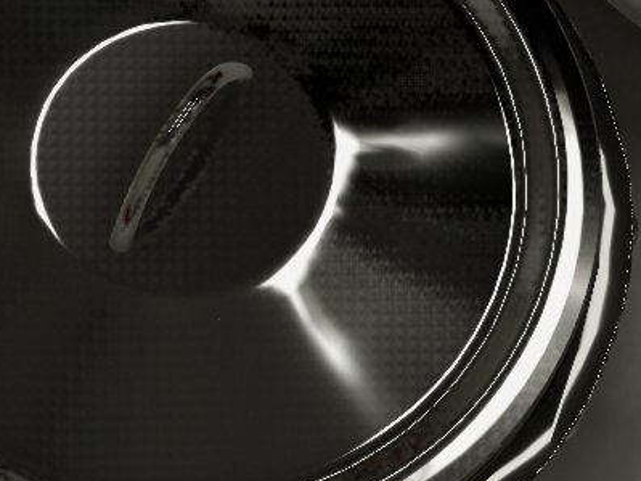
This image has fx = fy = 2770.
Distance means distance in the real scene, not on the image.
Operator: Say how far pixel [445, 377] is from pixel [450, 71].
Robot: About 3.8 centimetres.
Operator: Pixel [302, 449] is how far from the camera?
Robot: Pixel [302, 449] sits about 31.2 centimetres away.
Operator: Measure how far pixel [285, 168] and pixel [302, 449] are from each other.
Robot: Somewhere around 3.3 centimetres.
